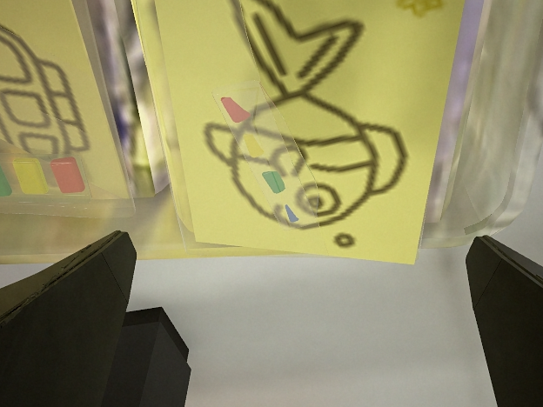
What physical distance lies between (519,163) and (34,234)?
19.4 cm

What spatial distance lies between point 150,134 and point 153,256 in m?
0.05

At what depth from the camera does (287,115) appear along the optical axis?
0.19 metres

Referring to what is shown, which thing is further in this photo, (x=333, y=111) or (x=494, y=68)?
(x=494, y=68)

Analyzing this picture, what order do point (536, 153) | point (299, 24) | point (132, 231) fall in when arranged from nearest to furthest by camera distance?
1. point (299, 24)
2. point (536, 153)
3. point (132, 231)

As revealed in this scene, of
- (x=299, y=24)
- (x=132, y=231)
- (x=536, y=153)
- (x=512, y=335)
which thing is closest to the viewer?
(x=512, y=335)

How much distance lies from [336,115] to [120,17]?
84 mm

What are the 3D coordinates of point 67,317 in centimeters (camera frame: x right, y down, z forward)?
(-4.0, 2.2, 11.4)

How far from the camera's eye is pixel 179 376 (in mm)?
367

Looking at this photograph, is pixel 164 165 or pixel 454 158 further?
pixel 164 165

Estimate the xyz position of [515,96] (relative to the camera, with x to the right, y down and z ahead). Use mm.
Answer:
(79, -35, 189)

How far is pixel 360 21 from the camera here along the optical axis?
0.16m

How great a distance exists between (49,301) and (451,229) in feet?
0.52

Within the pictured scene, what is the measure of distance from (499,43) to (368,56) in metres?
0.06

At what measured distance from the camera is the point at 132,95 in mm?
221

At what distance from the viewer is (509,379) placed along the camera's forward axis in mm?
122

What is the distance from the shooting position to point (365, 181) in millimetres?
198

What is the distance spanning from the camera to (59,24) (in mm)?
190

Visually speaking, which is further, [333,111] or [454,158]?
[454,158]

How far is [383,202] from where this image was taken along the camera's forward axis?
8.00 inches

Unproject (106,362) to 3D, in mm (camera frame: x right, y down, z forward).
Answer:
(-39, 37, 136)

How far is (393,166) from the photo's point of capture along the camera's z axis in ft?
0.63
